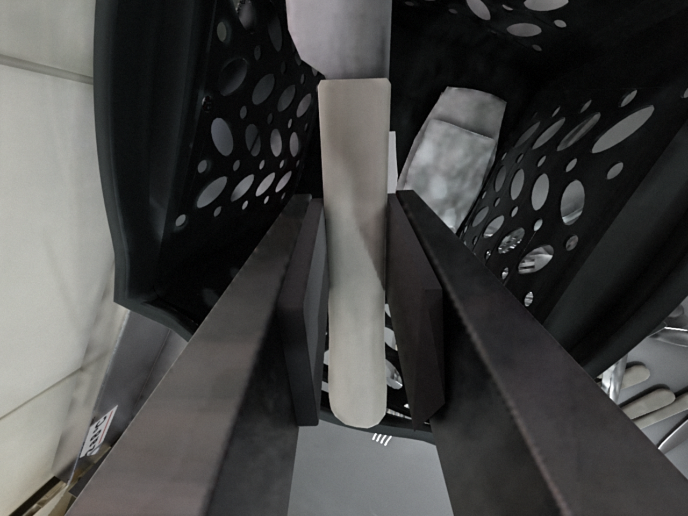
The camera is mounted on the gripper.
1. The beige handled knife at (353, 230) — depth (mm)?
67
2. Compute the depth of the beige handled utensil at (644, 420) in camera coordinates. (Unit: mm)
326
3. Tell me the distance between the camera and the point at (681, 27). (Unit: mm)
132
4. Please tell me the depth of the point at (311, 74) as seen from the camera. (Unit: mm)
257
5. In three-dimensional space, how far apart are the point at (156, 93) and the beige handled utensil at (644, 420) (mm)?
515
6. Depth estimate for the point at (198, 283), please. (Unit: mm)
214
7. Given the point at (156, 93) and the point at (418, 40), return the one closer to the camera.
point at (156, 93)
8. Depth estimate for the point at (565, 239), please. (Unit: mm)
150
